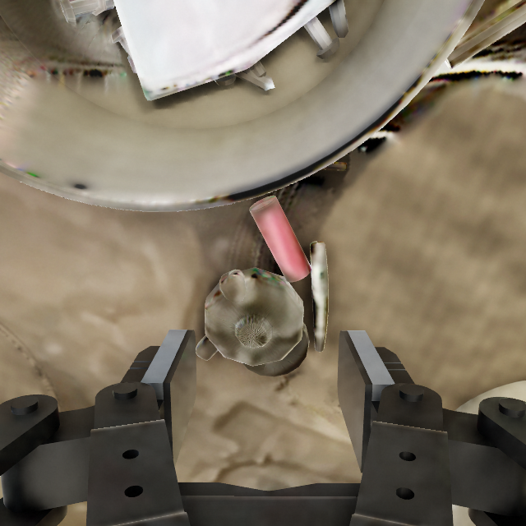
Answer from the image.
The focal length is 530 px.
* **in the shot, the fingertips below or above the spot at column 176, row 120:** Below.
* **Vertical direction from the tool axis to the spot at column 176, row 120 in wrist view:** Up.
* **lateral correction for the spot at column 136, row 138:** Left.
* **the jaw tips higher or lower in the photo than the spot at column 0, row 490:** Higher.
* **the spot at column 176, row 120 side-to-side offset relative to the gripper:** Left 2.7 centimetres.
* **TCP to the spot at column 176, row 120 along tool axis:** 2.3 centimetres.
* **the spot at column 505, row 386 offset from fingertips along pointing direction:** 4.1 centimetres.
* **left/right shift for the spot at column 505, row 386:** Right 8.8 centimetres.
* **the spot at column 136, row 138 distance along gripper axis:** 1.3 centimetres.
